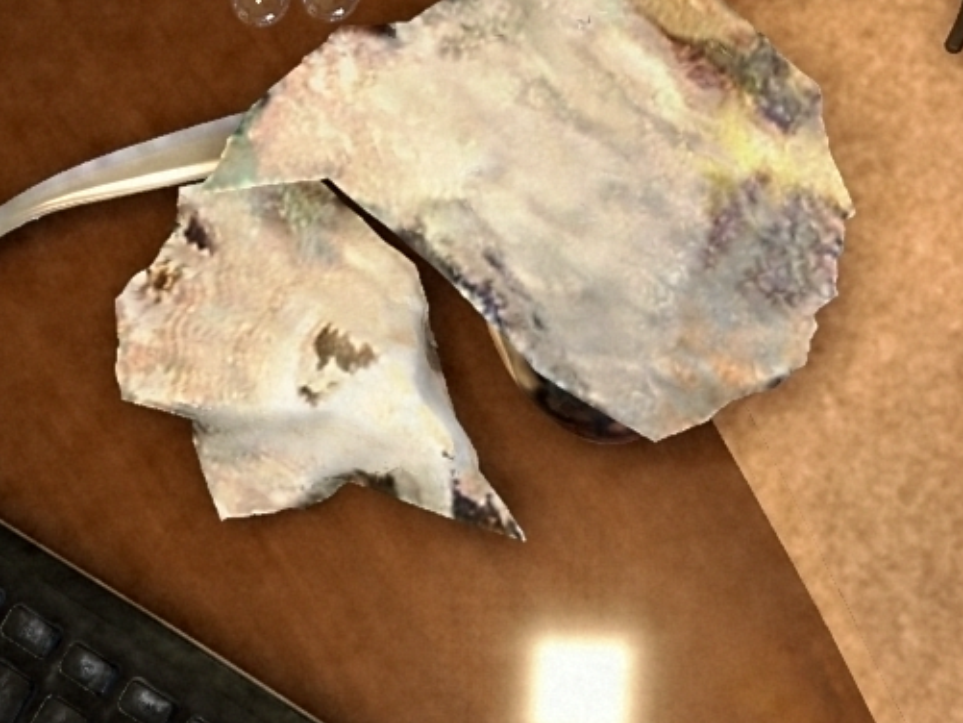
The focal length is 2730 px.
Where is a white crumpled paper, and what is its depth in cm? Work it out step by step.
Location: (293, 360)
Edge pixels: (315, 503), (335, 194)
Size in pixels = √((335 - 315)² + (503 - 194)²) = 310 px
Actual size ≈ 8.4 cm
Depth = focal length · actual size / size in pixels = 2730 · 8.4 / 310 = 74.0 cm
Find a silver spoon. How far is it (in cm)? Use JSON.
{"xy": [118, 168], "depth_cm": 75.9}
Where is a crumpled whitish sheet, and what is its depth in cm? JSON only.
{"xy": [671, 187], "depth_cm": 70.9}
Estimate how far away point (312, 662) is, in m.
0.74
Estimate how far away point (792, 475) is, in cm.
72.8
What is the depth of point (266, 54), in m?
0.78
